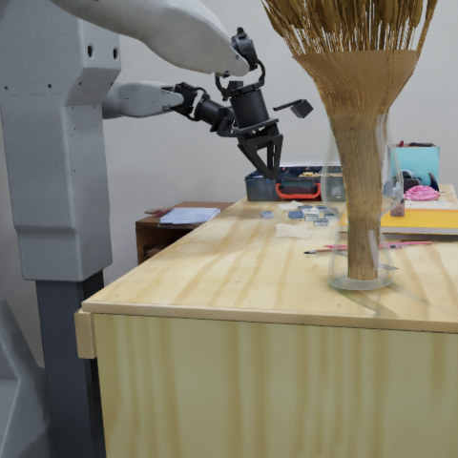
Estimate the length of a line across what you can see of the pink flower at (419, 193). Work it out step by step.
Actual span ≈ 6.4 cm
Opposite edges: (405, 193), (439, 193)
Apparent span = 439 - 405 = 34 px
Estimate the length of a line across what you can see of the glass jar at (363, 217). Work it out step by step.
Actual span ≈ 18.7 cm
Opposite edges: (358, 117), (367, 289)
Apparent span = sqrt((367 - 358)^2 + (289 - 117)^2) = 172 px
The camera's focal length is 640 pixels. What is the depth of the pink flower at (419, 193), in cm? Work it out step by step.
Depth = focal length * actual span / apparent span = 640 * 6.4 / 34 = 120.5 cm
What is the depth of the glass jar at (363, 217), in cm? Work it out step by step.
Depth = focal length * actual span / apparent span = 640 * 18.7 / 172 = 69.6 cm
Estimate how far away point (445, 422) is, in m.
0.63
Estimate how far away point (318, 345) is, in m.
0.65
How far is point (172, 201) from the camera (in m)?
2.28
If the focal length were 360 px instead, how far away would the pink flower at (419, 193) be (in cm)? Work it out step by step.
Depth = focal length * actual span / apparent span = 360 * 6.4 / 34 = 67.8 cm
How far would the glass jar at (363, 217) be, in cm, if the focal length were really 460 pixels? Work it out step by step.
Depth = focal length * actual span / apparent span = 460 * 18.7 / 172 = 50.0 cm
